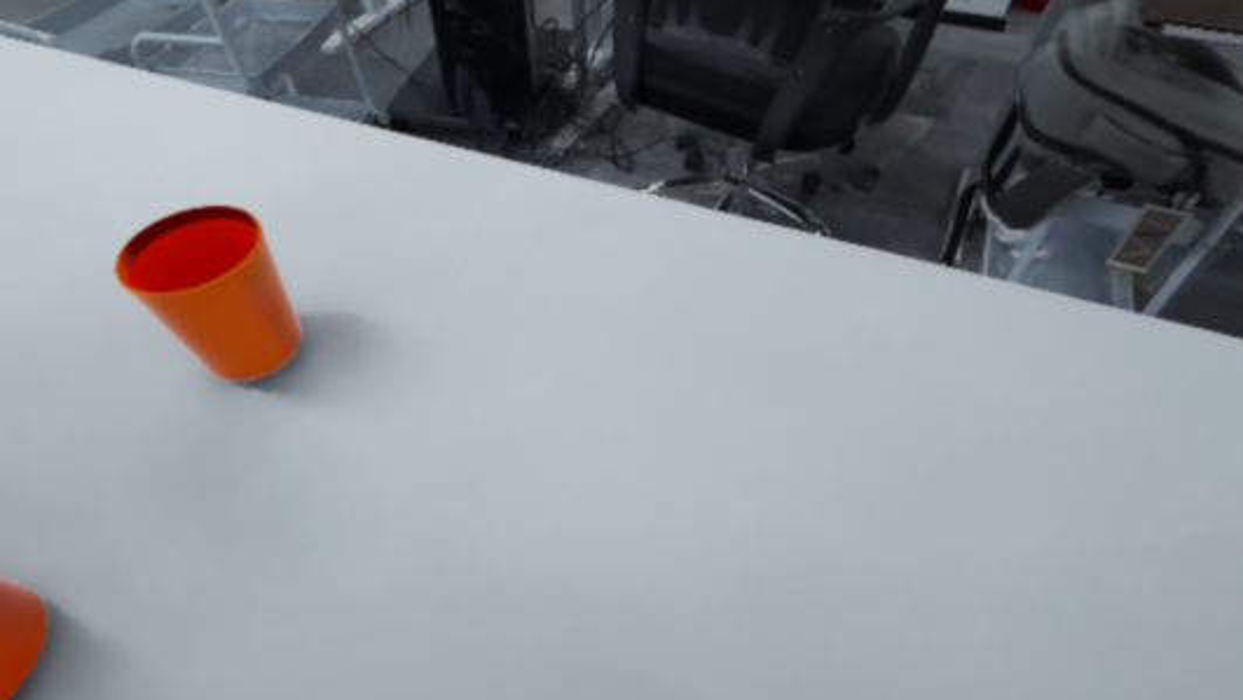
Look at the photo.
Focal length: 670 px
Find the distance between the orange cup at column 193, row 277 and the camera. About 0.378 m
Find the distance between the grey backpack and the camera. About 0.899 m
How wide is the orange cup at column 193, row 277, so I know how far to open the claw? About 0.068 m
